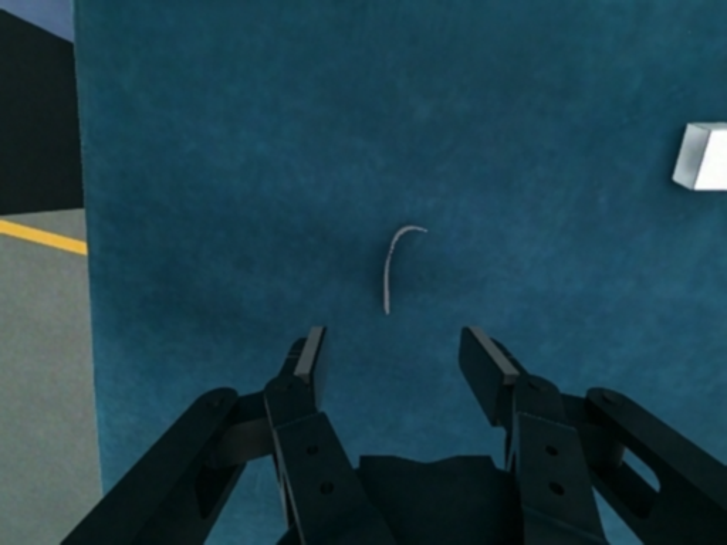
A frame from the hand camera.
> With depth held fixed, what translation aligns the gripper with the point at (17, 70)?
10.2 in left and 5.9 in up should do it.
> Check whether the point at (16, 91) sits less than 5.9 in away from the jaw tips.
No.
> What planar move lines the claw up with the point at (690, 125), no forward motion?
Move 7.4 in right and 4.2 in up to align with the point at (690, 125).
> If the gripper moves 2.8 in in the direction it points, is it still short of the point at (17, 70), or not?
Yes.
